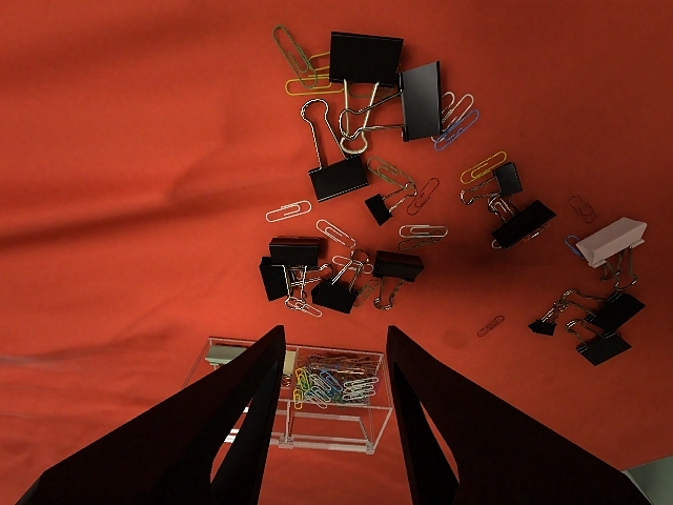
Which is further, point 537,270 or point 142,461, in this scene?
point 537,270

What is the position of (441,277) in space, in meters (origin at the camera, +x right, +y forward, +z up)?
(0.080, 0.195, -0.019)

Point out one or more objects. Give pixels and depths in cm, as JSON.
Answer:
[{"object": "black binder clip", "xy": [285, 254], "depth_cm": 16.8}]

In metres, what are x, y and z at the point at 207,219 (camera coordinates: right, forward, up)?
(-0.084, 0.167, 0.022)

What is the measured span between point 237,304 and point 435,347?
18.1cm

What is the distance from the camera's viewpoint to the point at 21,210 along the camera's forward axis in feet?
0.467

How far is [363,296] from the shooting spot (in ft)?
0.673

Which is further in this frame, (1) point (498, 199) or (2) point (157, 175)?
(1) point (498, 199)

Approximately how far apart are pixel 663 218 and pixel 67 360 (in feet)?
1.535

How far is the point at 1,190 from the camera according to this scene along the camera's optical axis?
143mm

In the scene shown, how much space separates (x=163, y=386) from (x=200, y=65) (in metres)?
0.296

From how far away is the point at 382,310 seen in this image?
0.213 meters

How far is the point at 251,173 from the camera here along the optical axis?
0.154 m

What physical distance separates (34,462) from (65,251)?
42.7 centimetres

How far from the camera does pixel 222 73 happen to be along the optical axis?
130 millimetres

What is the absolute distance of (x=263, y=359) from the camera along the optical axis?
0.267 ft

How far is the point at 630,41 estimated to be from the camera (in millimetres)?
123
